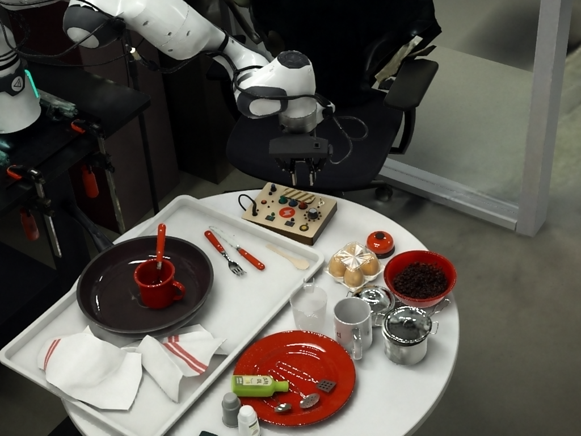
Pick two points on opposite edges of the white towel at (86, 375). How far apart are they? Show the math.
Actual size ~ 13.2 cm
Opposite edges: (75, 398), (105, 341)
Size in the image = sqrt((105 - 75)**2 + (398 - 341)**2) = 64 px
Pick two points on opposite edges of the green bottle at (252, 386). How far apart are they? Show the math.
Actual size ~ 12.1 cm
Opposite edges: (231, 386), (288, 386)
Size in the image = 288 - 231 = 57 px
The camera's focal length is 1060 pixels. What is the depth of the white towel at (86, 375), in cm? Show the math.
Distance = focal length * actual size / size in the image = 1060 * 13.2 / 64 = 218.6 cm
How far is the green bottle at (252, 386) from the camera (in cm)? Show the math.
Distance = focal length * actual size / size in the image = 1060 * 12.1 / 57 = 225.0 cm
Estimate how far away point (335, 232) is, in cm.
257.3
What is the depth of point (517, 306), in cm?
334.3
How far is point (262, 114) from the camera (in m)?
2.300
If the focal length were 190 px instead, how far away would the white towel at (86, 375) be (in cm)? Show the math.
Distance = focal length * actual size / size in the image = 190 * 13.2 / 64 = 39.2 cm
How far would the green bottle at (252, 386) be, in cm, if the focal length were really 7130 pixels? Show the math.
Distance = focal length * actual size / size in the image = 7130 * 12.1 / 57 = 1513.6 cm
